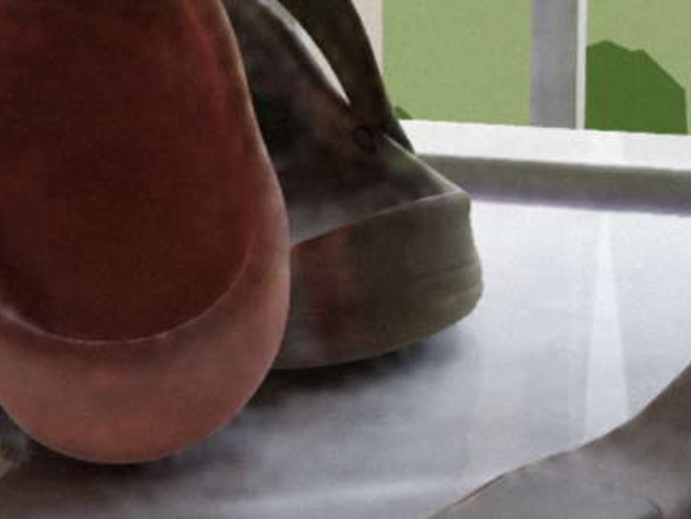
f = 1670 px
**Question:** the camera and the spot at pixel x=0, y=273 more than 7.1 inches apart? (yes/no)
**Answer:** yes

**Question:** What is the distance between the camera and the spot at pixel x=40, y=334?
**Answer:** About 13.0 inches.

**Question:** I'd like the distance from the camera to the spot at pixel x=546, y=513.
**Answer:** Roughly 10.2 inches from the viewpoint.

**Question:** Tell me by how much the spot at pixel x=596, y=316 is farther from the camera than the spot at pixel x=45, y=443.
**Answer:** by 3.6 inches

